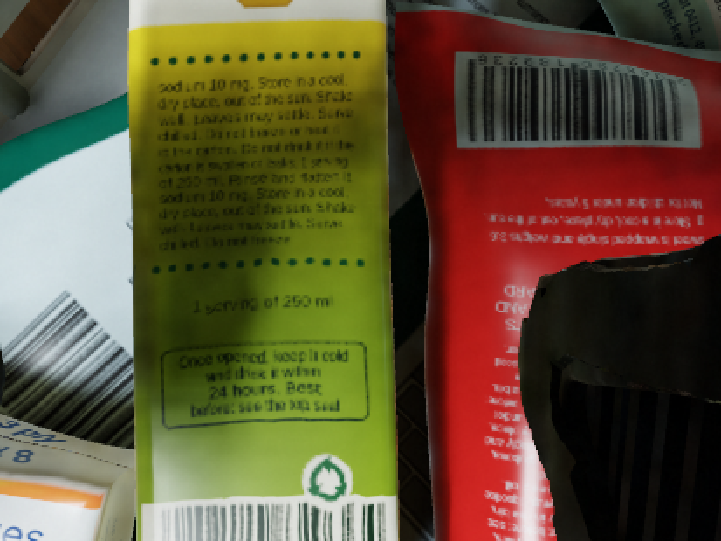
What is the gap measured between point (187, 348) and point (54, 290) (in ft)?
0.214

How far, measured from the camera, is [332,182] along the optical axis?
0.114 metres

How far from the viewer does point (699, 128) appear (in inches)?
5.50

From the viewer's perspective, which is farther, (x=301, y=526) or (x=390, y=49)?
(x=390, y=49)

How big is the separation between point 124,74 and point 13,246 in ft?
0.158

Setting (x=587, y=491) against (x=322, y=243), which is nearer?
(x=587, y=491)

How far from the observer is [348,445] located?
0.366 feet

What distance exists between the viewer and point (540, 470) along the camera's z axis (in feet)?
0.449

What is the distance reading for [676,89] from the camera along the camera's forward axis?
144 mm

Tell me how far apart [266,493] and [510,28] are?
0.313ft

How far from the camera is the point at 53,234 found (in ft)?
0.536

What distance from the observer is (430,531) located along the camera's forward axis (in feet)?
0.552

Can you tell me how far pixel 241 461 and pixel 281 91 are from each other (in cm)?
5.2

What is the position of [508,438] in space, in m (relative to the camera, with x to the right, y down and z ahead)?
(0.025, 0.028, 0.138)

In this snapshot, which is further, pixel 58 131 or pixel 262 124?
pixel 58 131

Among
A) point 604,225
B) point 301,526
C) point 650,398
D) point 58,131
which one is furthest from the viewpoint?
point 58,131

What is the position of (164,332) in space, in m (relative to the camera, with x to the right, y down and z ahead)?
(-0.027, 0.009, 0.112)

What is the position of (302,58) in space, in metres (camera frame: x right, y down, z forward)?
(-0.008, -0.030, 0.117)

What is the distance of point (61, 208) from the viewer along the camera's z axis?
16.4 centimetres

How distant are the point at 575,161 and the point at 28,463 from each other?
0.104 meters

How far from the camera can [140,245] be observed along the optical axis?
4.47 inches

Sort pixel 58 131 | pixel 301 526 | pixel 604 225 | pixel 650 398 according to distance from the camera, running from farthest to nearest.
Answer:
pixel 58 131
pixel 604 225
pixel 301 526
pixel 650 398

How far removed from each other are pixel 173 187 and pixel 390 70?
0.250 ft
